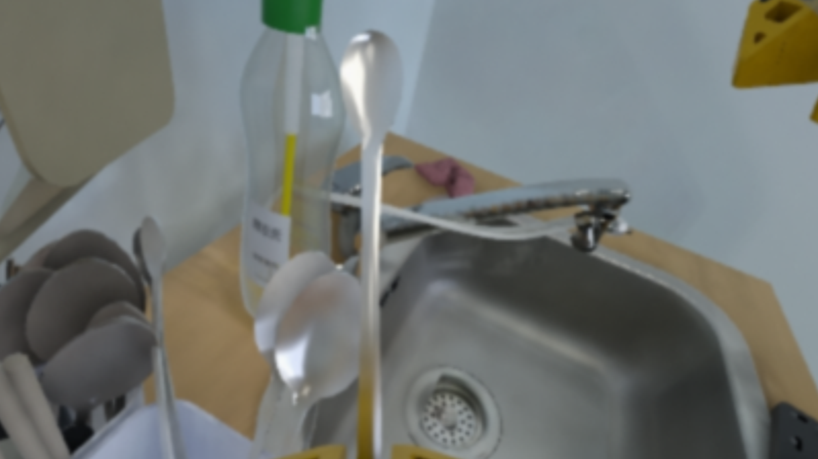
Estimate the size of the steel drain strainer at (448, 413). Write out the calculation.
Actual size: about 7.3 cm
Edge pixels: (426, 403), (483, 429)
Size in pixels = sqrt((483 - 426)^2 + (429 - 403)^2) = 63 px
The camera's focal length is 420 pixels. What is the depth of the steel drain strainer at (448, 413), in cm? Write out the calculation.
Distance from the camera = focal length * actual size / size in pixels = 420 * 7.3 / 63 = 48.7 cm
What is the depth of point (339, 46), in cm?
60.9
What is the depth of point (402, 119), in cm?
101.2
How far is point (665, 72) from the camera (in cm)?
78.4
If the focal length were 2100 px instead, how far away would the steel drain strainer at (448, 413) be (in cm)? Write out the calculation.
Distance from the camera = focal length * actual size / size in pixels = 2100 * 7.3 / 63 = 243.3 cm
